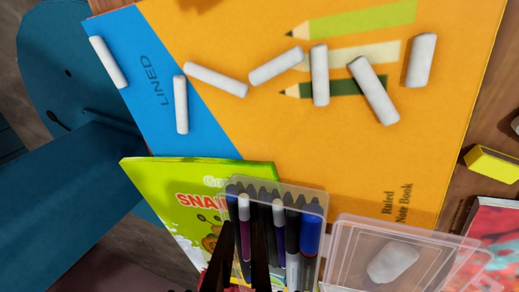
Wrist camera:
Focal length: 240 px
(1) How should the jaws travel relative to themselves to get to the white stick at (x=232, y=88)? No need to be exact.
Solution: 0.00m left, 0.10m up, 0.01m forward
(2) In the picture from the camera on the wrist, what's the up/down difference between the spot at pixel (x=304, y=134) and the gripper's direction line? No need to be exact.
Solution: 0.07m up
(3) Tell me which is closer to the gripper: the spot at pixel (x=79, y=30) or the spot at pixel (x=277, y=222).
Solution: The spot at pixel (x=277, y=222)
(4) Left/right offset of the spot at pixel (x=304, y=134) with respect to the end effector? No need to be exact.
Solution: 0.04m right
